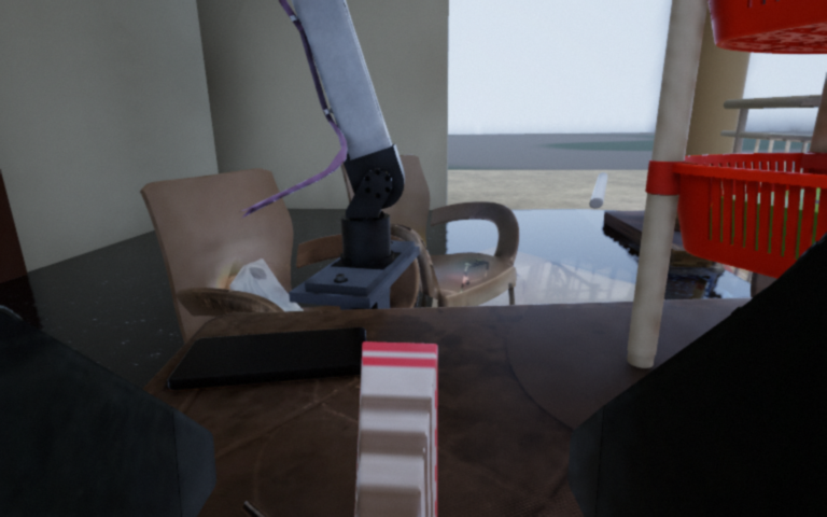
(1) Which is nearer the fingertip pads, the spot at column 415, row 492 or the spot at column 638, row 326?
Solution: spot at column 415, row 492
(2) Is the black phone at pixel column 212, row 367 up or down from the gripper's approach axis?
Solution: down
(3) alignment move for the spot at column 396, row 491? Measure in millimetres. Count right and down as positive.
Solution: [1, 21]
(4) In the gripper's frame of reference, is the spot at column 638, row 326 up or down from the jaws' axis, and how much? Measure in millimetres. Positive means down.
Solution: 57
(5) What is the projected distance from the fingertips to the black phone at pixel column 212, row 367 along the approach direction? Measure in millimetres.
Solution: 254
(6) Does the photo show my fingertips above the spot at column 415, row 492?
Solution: yes
